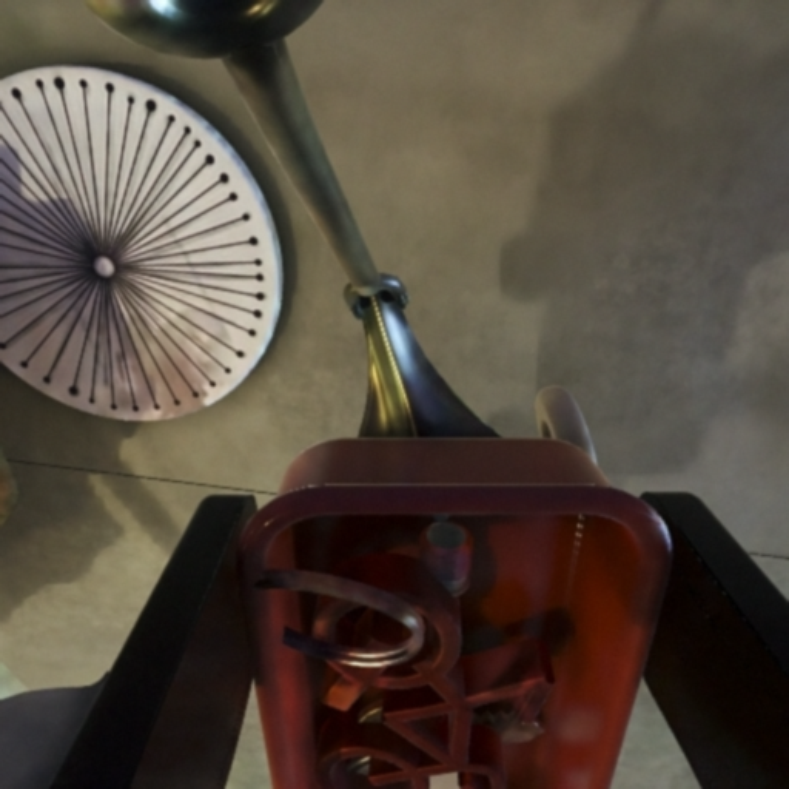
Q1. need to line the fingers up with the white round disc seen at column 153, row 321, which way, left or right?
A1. left

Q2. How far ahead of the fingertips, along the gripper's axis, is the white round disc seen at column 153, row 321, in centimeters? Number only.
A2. 9.7

